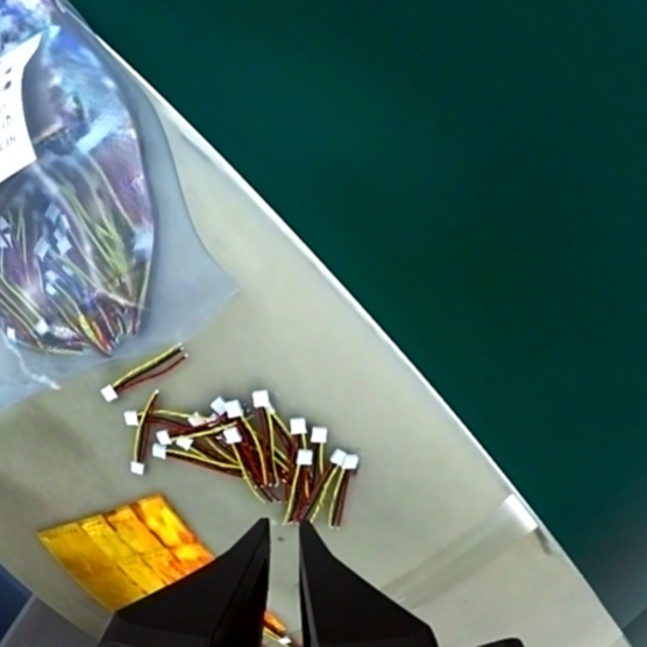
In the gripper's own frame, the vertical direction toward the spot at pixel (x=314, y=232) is up.
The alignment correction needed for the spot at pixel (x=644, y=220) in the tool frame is 22.2 cm to the right and 12.6 cm up.
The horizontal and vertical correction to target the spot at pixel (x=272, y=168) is 0.7 cm to the left and 13.3 cm up.
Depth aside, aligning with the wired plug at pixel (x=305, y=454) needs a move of 0.8 cm to the right and 0.5 cm up.
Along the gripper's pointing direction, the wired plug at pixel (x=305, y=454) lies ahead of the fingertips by 4.9 cm.
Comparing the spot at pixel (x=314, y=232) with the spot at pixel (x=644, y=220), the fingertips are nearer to the spot at pixel (x=314, y=232).
